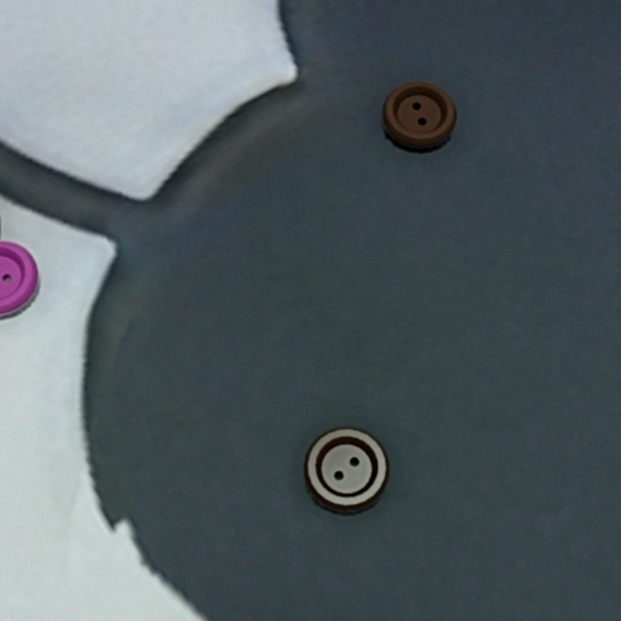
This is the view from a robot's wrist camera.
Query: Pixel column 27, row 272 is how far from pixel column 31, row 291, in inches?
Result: 0.1 in
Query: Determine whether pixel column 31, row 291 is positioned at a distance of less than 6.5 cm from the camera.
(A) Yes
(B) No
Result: B
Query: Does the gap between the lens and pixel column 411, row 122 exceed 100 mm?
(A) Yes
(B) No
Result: A
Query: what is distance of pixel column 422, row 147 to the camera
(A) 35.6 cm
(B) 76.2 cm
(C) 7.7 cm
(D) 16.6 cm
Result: D
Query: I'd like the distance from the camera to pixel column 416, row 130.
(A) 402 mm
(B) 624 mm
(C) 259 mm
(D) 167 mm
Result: D
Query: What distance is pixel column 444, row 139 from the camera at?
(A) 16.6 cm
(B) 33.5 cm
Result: A
